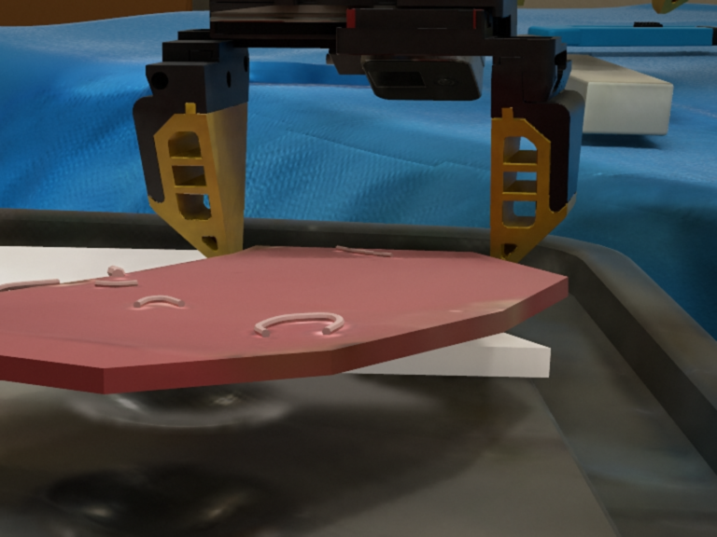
More than 100 cm between the camera and point <26, 379>?
No

Tell me how far into the scene the blue slab at <571, 37> sits, measured from the camera. Tell me briefly.
Approximately 137.5 cm.

Depth check: is point <317, 524> in front of point <287, 430> from the camera's point of view?
Yes

For the log: distance between the blue slab at <571, 37> and point <24, 532>? Tell me briefly.
Straight line: 91.3 cm.

What distance separates point <317, 524> from point <443, 505>? Tell me briefly.
About 3.9 cm.

Guess how far point <24, 532> is from the lens. Tell me briefly.
Roughly 51.5 cm from the viewpoint.

Checking: how far is point <443, 505> from my camera right now? Tell me briefly.
Estimated at 55.3 cm.

How far back from the lens is point <458, 496>? Tell me briefly.
Estimated at 56.2 cm.

